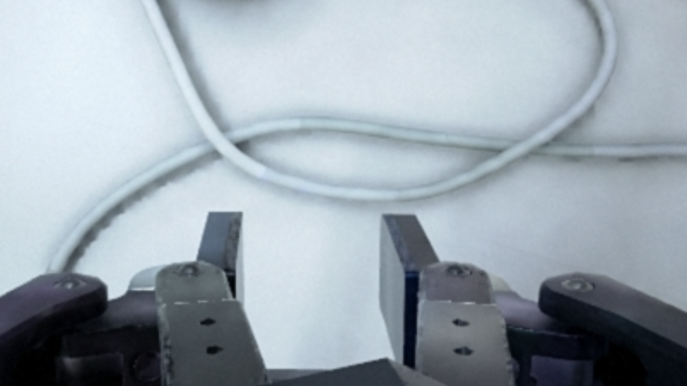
> which one closer to camera, the point at x=381, y=233 or the point at x=354, y=45?
1. the point at x=381, y=233 2. the point at x=354, y=45
1
> Next: the point at x=614, y=46 or the point at x=23, y=320, which is closer to the camera?
1. the point at x=23, y=320 2. the point at x=614, y=46
1
> Can you tell how far the point at x=378, y=171 is from the camera?
1. 836mm 2. 484mm
2
> In this picture, how far from the camera is the point at x=556, y=142?
1. 2064mm 2. 235mm 3. 1001mm 4. 486mm
4
> How far off is the point at x=528, y=110 from whoever took this picture?
1. 485mm 2. 238mm 3. 340mm
1
> how far the point at x=378, y=171 from the point at x=381, y=233
1. 72mm 2. 289mm 3. 144mm 4. 580mm
2
